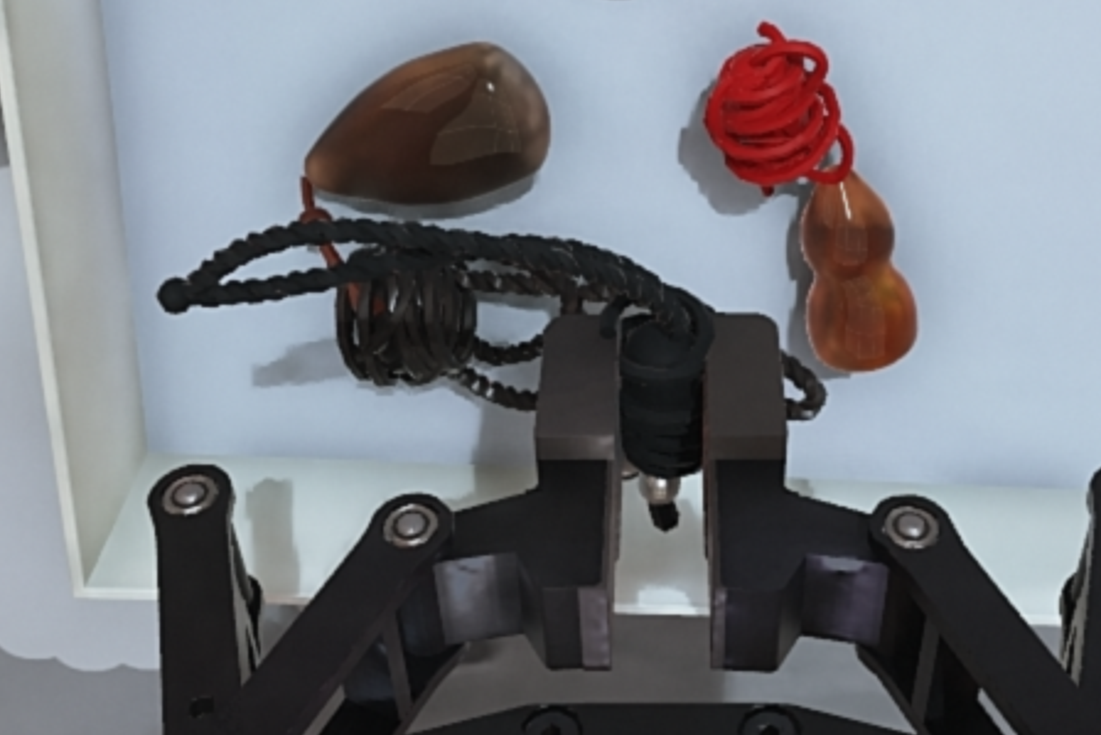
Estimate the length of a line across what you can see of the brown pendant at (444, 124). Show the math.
True span ≈ 3.5 cm
Edges: (314, 143), (550, 110)
Span in pixels = √((550 − 314)² + (143 − 110)²) = 238 px
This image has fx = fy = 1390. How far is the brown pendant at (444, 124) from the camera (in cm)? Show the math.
Depth = focal length × true span ÷ span in pixels = 1390 × 3.5 ÷ 238 = 20.4 cm
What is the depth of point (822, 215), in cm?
20.7
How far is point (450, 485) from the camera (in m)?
0.233
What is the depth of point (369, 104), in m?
0.194
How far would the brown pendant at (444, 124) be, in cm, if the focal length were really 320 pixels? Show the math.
Depth = focal length × true span ÷ span in pixels = 320 × 3.5 ÷ 238 = 4.7 cm
